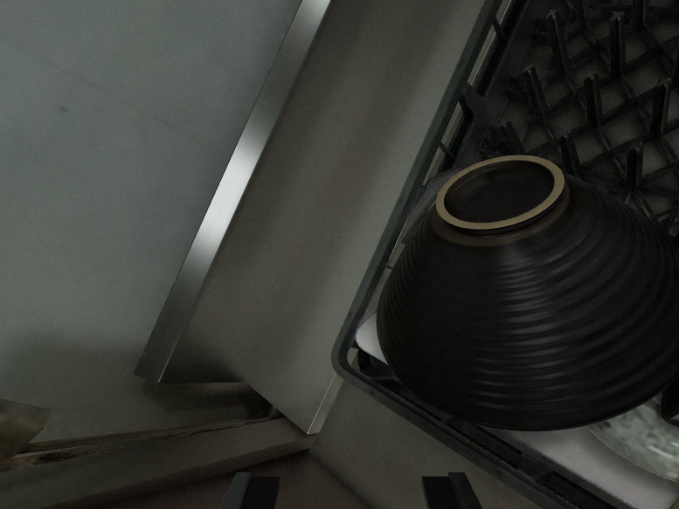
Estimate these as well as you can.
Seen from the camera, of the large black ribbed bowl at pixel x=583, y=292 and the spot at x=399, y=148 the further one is the spot at x=399, y=148.
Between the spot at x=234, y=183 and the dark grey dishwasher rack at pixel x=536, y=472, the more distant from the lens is the spot at x=234, y=183.
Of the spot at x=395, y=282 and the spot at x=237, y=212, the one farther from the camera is the spot at x=237, y=212.
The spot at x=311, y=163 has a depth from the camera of 53 centimeters.
